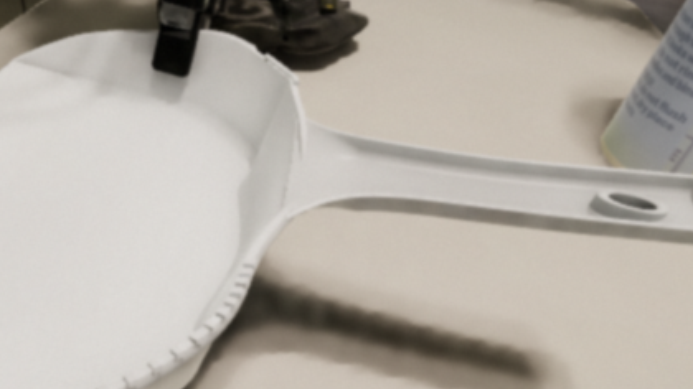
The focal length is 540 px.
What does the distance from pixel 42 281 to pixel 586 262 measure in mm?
279

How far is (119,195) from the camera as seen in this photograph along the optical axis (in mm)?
241

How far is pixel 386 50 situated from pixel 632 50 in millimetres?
237

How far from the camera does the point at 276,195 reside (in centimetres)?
22.5

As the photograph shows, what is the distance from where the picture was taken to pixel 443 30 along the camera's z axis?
56.3cm

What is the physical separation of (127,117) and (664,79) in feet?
1.044

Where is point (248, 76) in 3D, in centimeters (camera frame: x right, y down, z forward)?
(-5.6, -6.4, 28.0)

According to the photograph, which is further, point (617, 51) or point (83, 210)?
point (617, 51)

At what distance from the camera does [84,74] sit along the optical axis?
11.84 inches

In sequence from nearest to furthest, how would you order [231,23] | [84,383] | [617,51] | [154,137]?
1. [84,383]
2. [154,137]
3. [231,23]
4. [617,51]

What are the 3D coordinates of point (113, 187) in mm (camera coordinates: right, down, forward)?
(-116, -4, 244)

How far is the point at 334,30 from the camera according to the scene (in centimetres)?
44.3

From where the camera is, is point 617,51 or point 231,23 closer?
point 231,23

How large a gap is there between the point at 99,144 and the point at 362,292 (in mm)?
155

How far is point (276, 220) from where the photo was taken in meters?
0.176

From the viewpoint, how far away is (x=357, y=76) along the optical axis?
0.458 meters

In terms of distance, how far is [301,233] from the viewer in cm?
30.5
